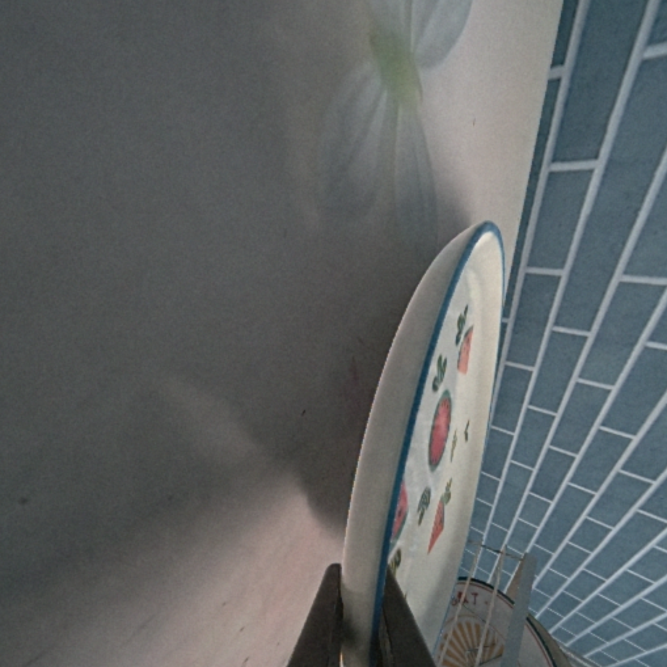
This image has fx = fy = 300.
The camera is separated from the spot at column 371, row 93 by 10 cm.
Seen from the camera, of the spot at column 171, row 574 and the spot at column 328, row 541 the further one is the spot at column 328, row 541.
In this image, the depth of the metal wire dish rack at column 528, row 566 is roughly 29 cm.
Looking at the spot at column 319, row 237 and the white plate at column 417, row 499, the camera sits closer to the spot at column 319, row 237.
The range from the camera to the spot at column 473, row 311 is 17 cm.
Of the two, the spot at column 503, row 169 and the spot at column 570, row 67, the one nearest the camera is the spot at column 503, row 169.
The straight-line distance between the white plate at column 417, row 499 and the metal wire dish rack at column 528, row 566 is 33 cm.
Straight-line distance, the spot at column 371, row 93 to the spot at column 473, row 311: 12 cm.
